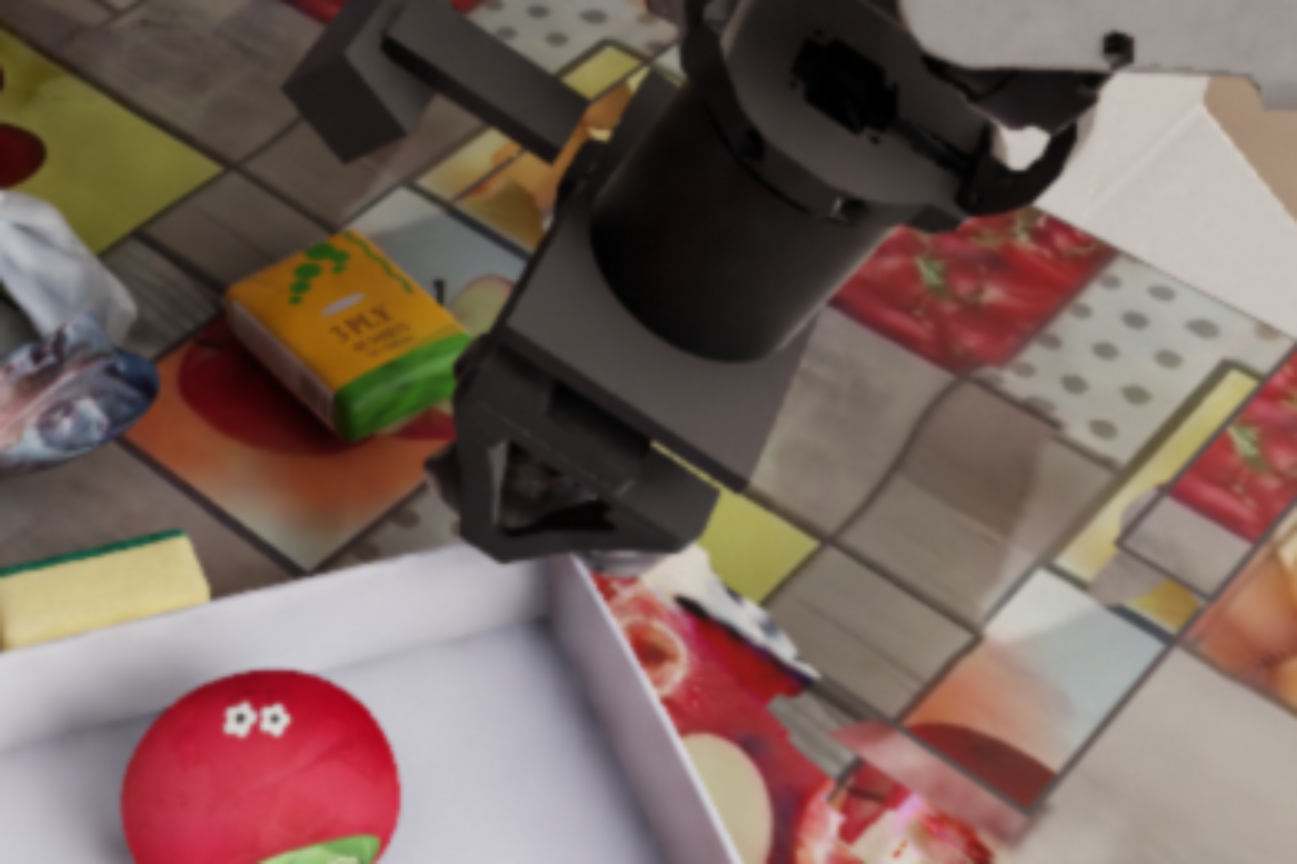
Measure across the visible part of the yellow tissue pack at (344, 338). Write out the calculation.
Real size ~ 5.6 cm
Edges: (293, 390), (406, 277)
Size in pixels = sqrt((406 - 293)**2 + (390 - 277)**2) = 160 px
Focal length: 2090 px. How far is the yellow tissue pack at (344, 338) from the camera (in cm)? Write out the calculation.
Distance = focal length * real size / size in pixels = 2090 * 5.6 / 160 = 73.2 cm
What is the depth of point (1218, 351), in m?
0.710
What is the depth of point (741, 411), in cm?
47.6
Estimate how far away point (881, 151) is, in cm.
43.9
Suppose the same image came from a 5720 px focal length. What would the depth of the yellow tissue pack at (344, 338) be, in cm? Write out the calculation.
Distance = focal length * real size / size in pixels = 5720 * 5.6 / 160 = 200.2 cm
